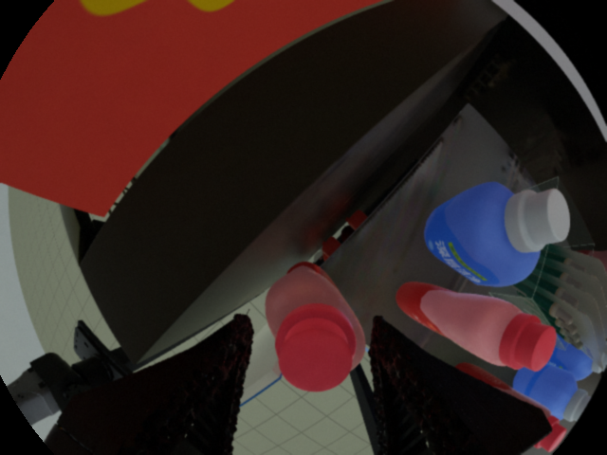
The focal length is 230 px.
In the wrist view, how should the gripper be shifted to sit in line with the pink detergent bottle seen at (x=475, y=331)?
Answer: right 105 mm, down 26 mm
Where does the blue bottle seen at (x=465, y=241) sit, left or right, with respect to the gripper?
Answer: right
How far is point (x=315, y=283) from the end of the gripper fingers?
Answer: 26 mm
